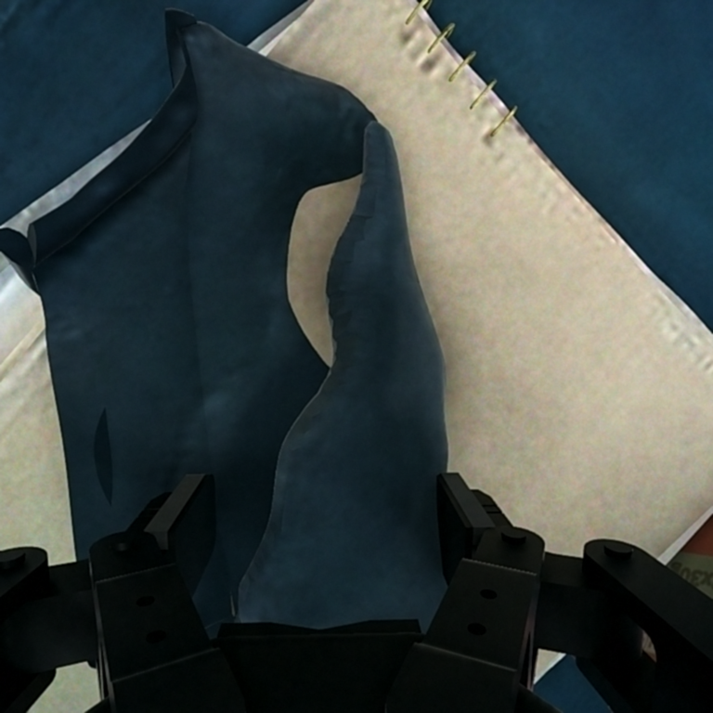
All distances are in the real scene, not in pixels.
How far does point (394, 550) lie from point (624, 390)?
104mm

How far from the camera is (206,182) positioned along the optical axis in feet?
0.48

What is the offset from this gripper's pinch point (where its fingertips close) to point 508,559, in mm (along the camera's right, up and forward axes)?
(37, 5, -50)

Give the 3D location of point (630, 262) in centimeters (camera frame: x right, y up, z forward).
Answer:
(9.1, 3.1, 18.0)

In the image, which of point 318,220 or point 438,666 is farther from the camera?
point 318,220

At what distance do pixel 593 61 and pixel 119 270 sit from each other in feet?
0.54

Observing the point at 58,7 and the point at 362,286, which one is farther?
the point at 58,7

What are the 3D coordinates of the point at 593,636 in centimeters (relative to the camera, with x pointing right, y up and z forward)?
(4.4, -5.2, 10.2)

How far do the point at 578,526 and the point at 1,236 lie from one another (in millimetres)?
198

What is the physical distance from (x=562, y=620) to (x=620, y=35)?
0.18 m

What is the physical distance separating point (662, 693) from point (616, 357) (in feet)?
0.39

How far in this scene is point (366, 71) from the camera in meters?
0.17

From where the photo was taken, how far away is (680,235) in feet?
0.63

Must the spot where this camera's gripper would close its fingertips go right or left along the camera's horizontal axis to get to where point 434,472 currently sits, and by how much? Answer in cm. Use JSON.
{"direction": "right", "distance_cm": 3.0}

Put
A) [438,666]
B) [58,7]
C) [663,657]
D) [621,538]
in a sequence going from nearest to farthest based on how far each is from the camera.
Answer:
[438,666] < [663,657] < [58,7] < [621,538]

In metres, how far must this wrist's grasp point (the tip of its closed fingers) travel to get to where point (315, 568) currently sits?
0.02

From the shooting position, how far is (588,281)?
0.590ft

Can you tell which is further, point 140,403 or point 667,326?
point 667,326

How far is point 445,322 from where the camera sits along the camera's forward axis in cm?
17.9

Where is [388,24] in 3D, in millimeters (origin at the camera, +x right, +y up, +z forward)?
(10, 100, 164)

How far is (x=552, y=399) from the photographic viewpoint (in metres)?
0.18

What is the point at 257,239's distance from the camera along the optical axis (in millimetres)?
166

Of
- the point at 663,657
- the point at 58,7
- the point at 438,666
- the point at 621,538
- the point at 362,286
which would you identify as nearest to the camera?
the point at 438,666

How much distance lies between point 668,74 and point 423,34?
87mm

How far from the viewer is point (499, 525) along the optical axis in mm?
127

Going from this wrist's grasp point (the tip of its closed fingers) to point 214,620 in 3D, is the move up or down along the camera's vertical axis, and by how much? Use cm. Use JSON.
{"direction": "down", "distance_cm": 4.2}

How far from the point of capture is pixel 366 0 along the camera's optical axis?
0.16m
